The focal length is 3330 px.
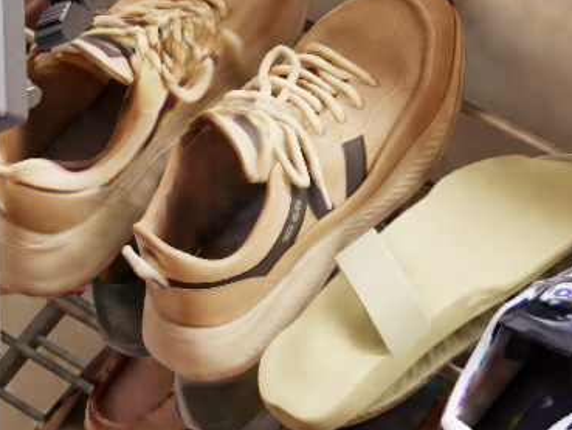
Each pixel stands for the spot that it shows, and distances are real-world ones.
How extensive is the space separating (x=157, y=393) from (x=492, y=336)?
1.808ft

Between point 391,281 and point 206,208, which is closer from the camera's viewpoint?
point 391,281

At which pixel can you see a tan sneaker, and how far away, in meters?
(241, 269), 1.987 meters

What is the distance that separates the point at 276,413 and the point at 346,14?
0.886 feet

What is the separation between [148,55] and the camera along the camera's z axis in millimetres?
2046

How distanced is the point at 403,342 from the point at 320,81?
0.184 meters

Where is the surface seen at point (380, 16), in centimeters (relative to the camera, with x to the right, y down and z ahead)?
(5.9, -12.3, 207.0)

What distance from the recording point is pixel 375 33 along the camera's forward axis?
2064 millimetres

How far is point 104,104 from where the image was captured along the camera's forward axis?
7.058 ft

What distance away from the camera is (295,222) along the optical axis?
1.997 m

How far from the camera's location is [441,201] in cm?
200.7

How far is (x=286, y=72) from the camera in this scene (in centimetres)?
204.4

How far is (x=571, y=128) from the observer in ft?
7.076

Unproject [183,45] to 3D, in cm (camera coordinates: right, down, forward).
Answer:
(-6.4, -10.5, 207.8)

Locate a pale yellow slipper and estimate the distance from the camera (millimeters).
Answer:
(496, 216), 1989 millimeters

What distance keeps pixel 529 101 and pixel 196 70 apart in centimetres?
23.5

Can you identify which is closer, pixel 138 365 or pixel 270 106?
pixel 270 106

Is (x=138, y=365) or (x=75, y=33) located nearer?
(x=75, y=33)

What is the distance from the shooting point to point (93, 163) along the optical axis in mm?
2048
